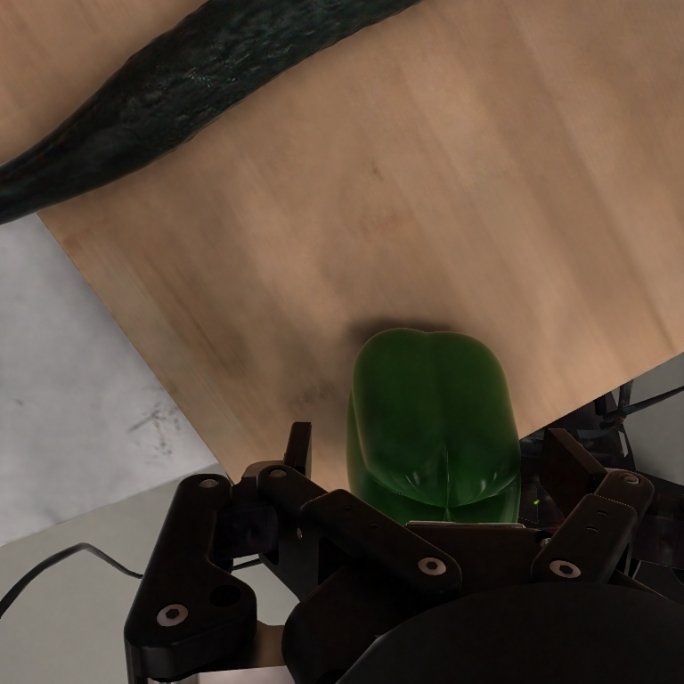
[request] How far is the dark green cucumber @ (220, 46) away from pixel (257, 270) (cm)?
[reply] 8.9
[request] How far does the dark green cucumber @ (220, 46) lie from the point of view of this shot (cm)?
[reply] 18.9
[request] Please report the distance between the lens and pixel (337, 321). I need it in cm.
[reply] 24.7
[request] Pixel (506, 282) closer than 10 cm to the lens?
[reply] No.
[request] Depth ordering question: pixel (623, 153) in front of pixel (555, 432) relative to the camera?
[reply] No.
